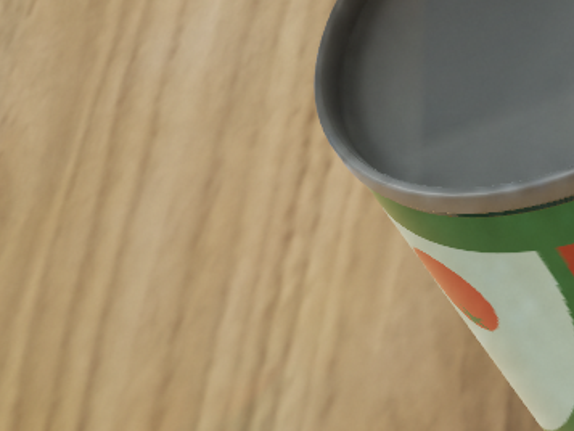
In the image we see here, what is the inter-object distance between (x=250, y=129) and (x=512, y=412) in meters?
0.10

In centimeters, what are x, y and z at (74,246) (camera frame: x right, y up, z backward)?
(-3.5, -0.5, -59.5)

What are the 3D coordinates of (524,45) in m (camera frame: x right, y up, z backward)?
(0.026, 0.019, -0.398)

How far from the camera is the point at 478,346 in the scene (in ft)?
1.72

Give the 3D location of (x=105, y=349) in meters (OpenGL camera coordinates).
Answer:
(-0.029, -0.021, -0.571)

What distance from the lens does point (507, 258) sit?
38.7 cm

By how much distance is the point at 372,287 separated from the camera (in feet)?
1.79

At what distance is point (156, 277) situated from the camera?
577 millimetres

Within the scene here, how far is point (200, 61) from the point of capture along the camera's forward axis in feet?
2.01

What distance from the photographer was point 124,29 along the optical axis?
63.2 centimetres

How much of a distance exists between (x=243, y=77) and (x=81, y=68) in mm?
40

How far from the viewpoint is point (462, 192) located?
1.248 feet

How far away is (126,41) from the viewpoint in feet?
2.06

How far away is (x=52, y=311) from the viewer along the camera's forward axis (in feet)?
1.92
